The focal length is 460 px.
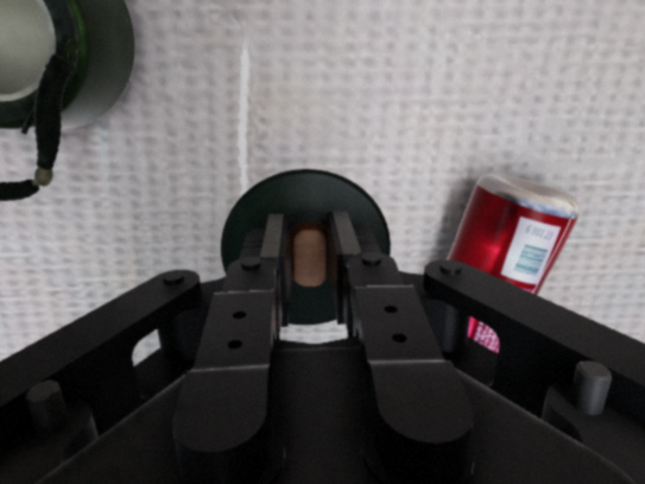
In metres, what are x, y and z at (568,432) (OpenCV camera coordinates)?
(0.040, 0.031, 0.078)

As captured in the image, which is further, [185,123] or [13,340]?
[13,340]

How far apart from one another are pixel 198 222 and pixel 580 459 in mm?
257

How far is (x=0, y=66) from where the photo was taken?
24.0cm

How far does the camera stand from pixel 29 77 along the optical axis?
0.800 ft

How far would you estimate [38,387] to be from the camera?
0.075m

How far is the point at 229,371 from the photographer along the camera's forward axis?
0.067 meters

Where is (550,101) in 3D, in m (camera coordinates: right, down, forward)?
(0.137, -0.084, 0.278)

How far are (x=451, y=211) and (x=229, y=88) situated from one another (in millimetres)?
159

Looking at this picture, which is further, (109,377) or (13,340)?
(13,340)

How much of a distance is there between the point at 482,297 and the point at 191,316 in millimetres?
66

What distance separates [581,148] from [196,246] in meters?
0.252

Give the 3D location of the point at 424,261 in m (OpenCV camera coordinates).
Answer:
(0.069, 0.013, 0.313)

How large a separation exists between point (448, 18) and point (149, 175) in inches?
7.74

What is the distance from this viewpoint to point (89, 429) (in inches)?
3.07

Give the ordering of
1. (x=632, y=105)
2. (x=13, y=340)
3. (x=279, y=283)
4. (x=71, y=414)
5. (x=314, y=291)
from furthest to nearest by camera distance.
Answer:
1. (x=13, y=340)
2. (x=632, y=105)
3. (x=314, y=291)
4. (x=279, y=283)
5. (x=71, y=414)

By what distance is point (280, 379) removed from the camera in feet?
0.254

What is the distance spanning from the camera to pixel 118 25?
219mm

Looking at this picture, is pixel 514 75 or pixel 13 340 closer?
pixel 514 75

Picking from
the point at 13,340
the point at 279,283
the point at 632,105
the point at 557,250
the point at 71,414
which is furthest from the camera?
the point at 13,340

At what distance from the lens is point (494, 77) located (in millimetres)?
269

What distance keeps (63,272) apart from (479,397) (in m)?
0.296

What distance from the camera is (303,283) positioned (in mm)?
160
